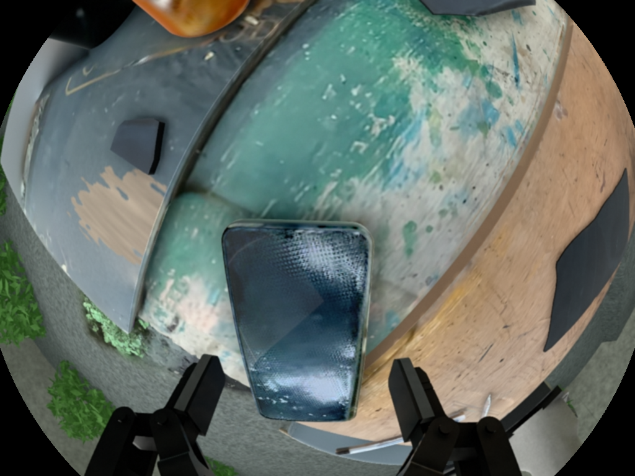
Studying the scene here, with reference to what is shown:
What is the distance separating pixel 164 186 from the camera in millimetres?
105

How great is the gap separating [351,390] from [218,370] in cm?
9.2

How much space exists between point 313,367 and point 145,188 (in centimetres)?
14.7

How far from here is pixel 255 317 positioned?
0.394 feet

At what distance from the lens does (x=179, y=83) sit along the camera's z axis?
8.9 cm

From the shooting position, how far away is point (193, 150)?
10.7cm

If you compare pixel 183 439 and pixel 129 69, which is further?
pixel 129 69

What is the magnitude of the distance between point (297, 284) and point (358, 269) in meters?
0.031

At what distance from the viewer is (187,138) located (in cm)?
9.8

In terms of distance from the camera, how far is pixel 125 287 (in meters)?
0.121

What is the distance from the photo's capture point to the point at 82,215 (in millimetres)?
107

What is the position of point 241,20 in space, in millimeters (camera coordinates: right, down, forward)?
(-41, -118, 81)

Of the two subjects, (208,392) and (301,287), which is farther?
(301,287)

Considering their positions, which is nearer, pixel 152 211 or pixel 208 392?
pixel 208 392

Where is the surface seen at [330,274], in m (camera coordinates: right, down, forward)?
(0.007, 0.018, 0.113)

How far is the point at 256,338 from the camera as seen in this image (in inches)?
4.88

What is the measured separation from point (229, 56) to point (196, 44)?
0.025 meters
